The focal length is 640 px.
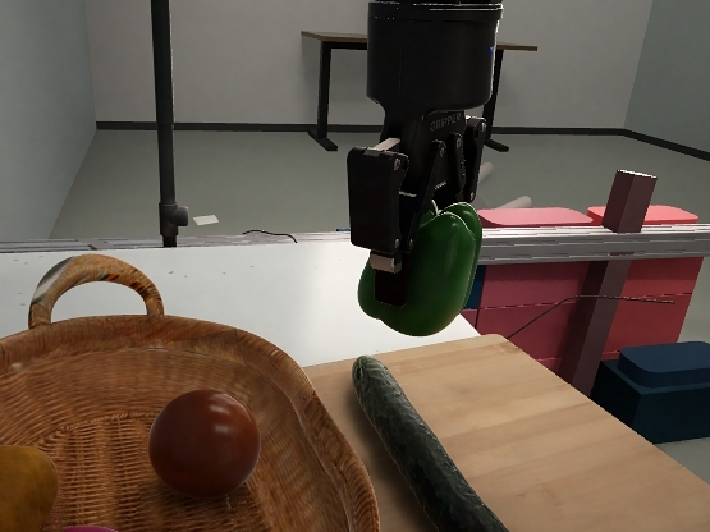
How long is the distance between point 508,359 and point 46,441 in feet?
1.389

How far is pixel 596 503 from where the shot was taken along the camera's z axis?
1.495ft

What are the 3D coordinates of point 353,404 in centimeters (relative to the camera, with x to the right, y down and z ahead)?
(-0.1, 12.0, 55.0)

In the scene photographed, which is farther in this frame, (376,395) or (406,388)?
(406,388)

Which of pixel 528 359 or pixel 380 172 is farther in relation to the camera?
pixel 528 359

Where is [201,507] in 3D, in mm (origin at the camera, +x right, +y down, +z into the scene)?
(-100, 158, 410)

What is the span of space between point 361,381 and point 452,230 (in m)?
0.188

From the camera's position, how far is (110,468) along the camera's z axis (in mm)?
437

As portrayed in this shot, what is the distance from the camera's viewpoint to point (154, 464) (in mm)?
403

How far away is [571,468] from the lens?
49.0 cm

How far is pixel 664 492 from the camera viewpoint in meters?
0.472

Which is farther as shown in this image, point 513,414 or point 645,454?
point 513,414

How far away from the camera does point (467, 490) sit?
16.13 inches

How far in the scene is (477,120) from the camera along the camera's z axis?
44.3 cm

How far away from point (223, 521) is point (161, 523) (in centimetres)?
3.8

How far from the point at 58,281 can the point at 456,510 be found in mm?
333

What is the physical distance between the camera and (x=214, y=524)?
1.300 feet
